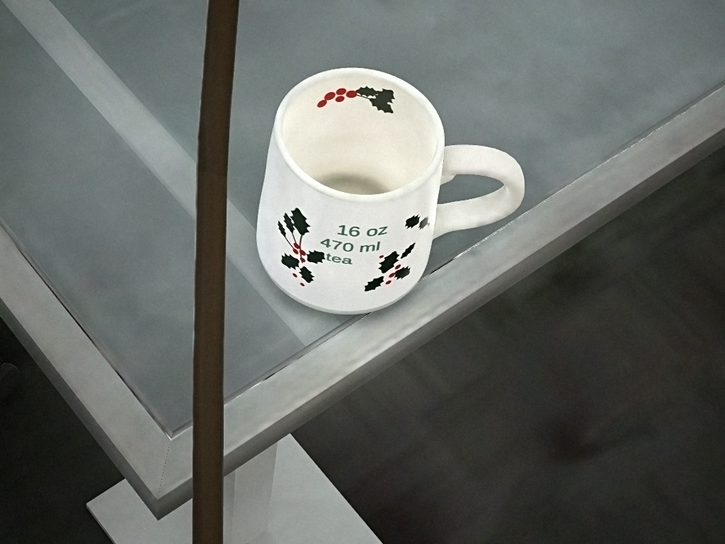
line length the white mug seen at x=362, y=202 to the surface at x=323, y=492:
1239 mm.
the surface at x=638, y=147 to the surface at x=563, y=229 dist:
83 mm.
farther item, the surface at x=329, y=534 vs the surface at x=638, y=147:
The surface at x=329, y=534.
camera depth of the white mug seen at x=362, y=202:
757 mm.
range the surface at x=226, y=147 to the surface at x=329, y=534:
1756 mm.
the surface at x=282, y=392 depth value:
812 mm.
the surface at x=226, y=147 depth:
202 mm.
